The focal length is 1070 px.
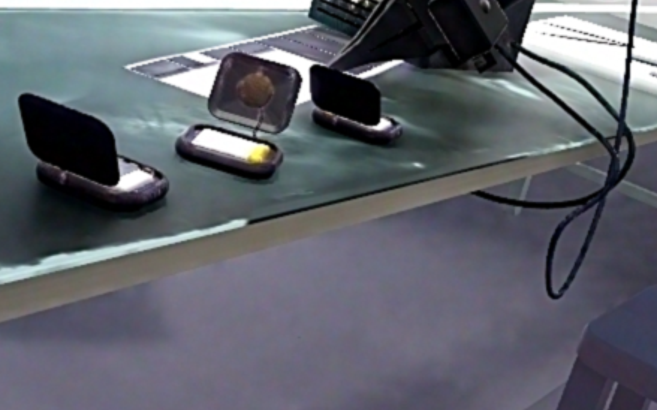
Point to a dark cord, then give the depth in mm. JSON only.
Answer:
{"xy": [578, 211], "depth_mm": 737}

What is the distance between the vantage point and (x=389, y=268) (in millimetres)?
2497

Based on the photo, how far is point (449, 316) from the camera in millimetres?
2334

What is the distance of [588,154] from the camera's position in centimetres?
79.4

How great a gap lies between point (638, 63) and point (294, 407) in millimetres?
958

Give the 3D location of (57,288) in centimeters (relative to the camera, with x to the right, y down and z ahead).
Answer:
(-9.7, 3.0, 38.2)

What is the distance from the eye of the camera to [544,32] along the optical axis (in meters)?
1.120

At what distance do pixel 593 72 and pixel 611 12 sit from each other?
59.9 centimetres

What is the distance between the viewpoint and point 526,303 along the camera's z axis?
251.7 centimetres

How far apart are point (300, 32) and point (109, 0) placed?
0.156 metres

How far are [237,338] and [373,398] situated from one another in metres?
0.271

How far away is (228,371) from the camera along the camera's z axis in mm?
1871

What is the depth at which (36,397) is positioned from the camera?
5.401ft

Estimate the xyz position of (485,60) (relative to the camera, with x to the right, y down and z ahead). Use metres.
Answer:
(0.102, -0.094, 0.699)

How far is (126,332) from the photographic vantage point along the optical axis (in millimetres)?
1901
